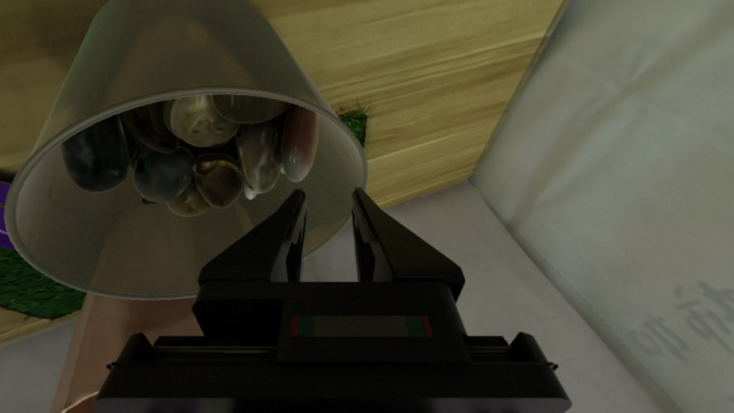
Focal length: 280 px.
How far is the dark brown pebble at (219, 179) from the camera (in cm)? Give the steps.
Real size ≈ 4.2 cm
Endpoints: (210, 153), (228, 206)
Size in pixels = √((228 − 210)² + (206 − 153)²) = 56 px
Depth = focal length × real size / size in pixels = 280 × 4.2 / 56 = 21.0 cm
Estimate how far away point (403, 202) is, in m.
0.564
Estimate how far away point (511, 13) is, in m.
0.324
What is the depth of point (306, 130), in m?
0.187
